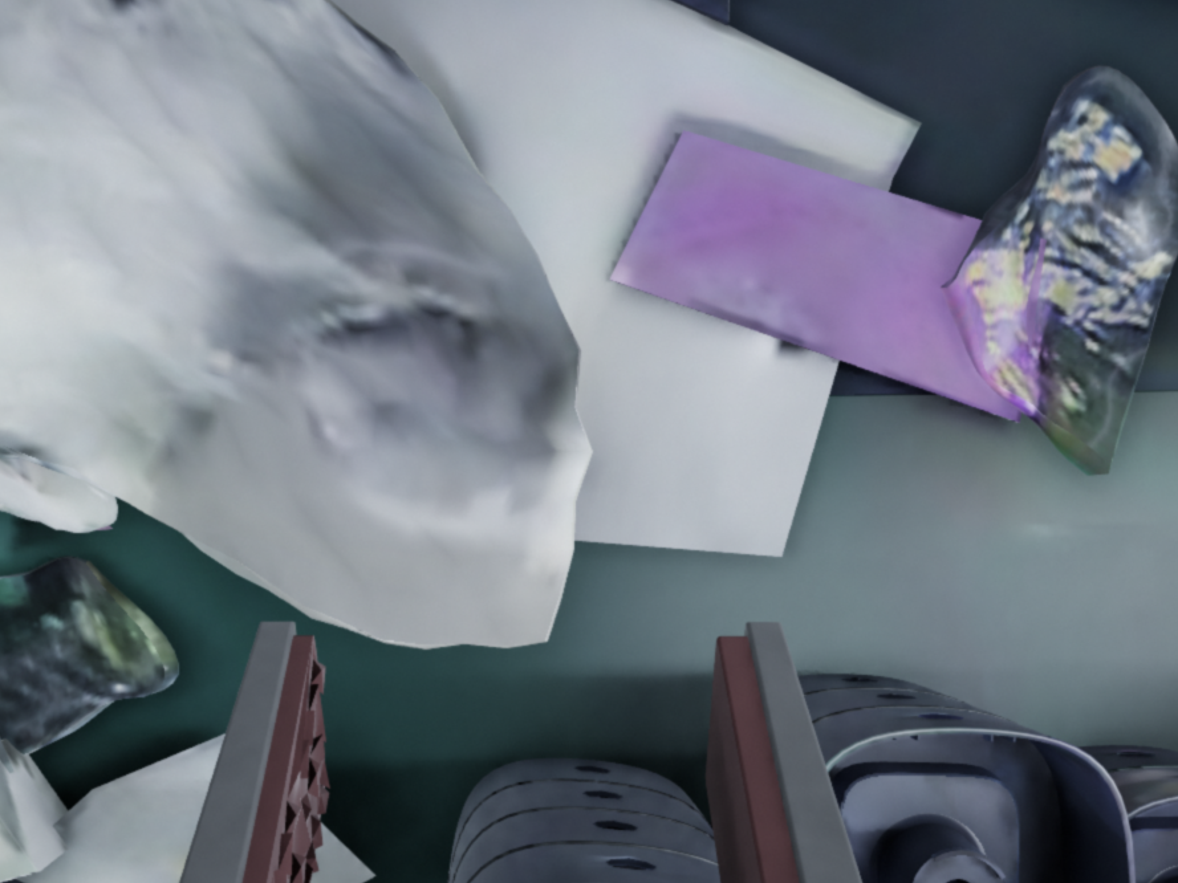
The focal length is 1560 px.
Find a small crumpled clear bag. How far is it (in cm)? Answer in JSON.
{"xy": [1109, 259], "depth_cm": 50.3}
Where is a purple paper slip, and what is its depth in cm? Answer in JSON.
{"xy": [845, 271], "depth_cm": 49.8}
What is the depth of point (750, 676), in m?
0.149
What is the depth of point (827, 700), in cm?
43.4
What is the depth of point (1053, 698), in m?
0.500
